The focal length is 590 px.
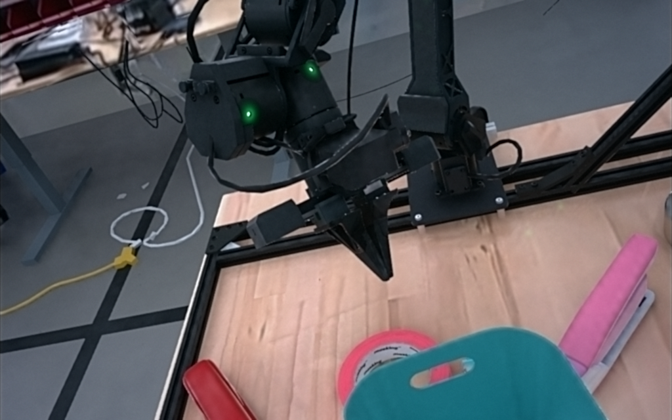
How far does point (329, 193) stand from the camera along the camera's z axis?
0.516 m

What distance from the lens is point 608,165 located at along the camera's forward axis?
0.798 m

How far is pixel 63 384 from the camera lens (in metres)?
2.026

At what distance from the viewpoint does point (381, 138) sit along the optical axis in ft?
1.478

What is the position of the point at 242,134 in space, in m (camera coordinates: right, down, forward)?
(-0.071, -0.057, 0.444)

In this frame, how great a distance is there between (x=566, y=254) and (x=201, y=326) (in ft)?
1.546

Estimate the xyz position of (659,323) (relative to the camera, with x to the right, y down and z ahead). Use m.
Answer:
(0.328, 0.116, 0.596)

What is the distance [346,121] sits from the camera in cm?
49.5

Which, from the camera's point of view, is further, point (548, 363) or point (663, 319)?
point (663, 319)

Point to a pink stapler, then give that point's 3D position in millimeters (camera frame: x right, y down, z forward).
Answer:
(598, 315), at (243, 98, 545)

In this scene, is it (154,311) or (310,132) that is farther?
(154,311)

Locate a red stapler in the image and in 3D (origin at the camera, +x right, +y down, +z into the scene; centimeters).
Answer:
(220, 400), at (-12.0, 19.9, 61.3)

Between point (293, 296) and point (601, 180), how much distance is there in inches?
16.79

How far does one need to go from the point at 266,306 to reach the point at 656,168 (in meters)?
0.529

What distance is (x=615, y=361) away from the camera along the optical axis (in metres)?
0.579

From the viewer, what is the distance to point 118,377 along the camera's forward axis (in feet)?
6.476

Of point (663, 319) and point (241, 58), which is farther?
point (663, 319)

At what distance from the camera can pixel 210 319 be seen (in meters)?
0.796

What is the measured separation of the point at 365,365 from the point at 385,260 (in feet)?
0.589
